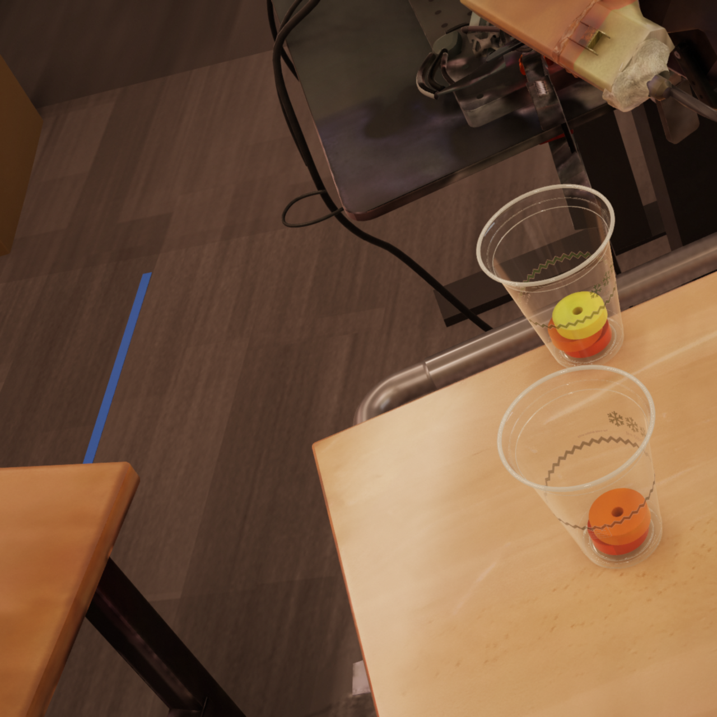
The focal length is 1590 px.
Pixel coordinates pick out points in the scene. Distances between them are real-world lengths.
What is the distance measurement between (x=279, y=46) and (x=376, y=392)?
0.454m

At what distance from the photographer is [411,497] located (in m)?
1.084

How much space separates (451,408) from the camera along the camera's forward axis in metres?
1.128

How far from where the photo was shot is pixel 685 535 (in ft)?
3.207

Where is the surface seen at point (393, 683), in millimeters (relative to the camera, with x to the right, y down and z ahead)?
(22, 201, 984)

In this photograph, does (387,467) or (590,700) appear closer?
(590,700)

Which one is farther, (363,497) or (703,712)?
(363,497)

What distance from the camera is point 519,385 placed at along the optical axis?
111.8 centimetres

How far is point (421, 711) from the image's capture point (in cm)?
96.2

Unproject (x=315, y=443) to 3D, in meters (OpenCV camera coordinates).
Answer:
(-0.031, 0.062, 1.155)

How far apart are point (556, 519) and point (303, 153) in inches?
25.16

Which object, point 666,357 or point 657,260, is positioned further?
point 657,260

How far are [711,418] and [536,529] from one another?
135mm

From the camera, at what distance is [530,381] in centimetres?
111.7

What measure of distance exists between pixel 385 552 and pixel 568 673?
0.169 m

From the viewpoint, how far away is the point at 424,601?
101.8 cm

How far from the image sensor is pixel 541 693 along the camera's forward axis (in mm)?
939
